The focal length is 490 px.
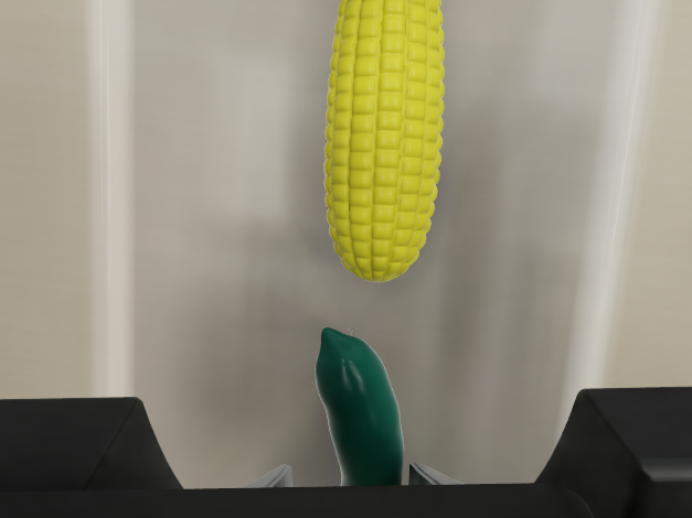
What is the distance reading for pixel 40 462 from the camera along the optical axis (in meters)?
0.042

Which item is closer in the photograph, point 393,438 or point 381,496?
point 381,496

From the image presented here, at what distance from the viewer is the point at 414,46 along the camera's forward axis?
111mm

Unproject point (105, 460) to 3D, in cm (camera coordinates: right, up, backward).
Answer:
(-2.1, -1.7, -4.3)

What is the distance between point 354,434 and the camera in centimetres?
14.1

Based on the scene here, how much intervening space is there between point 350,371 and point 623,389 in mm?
94

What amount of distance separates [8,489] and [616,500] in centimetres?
5.1

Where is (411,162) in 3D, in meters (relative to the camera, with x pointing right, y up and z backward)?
(0.015, 0.024, -0.116)

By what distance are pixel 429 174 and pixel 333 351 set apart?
56 millimetres

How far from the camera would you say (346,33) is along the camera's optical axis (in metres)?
0.114

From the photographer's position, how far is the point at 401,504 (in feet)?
0.124

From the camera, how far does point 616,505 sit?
0.046 meters

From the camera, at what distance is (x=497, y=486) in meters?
0.039

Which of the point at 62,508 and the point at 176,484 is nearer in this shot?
the point at 62,508

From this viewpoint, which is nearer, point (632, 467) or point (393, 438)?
point (632, 467)

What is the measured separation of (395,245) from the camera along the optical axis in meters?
0.122
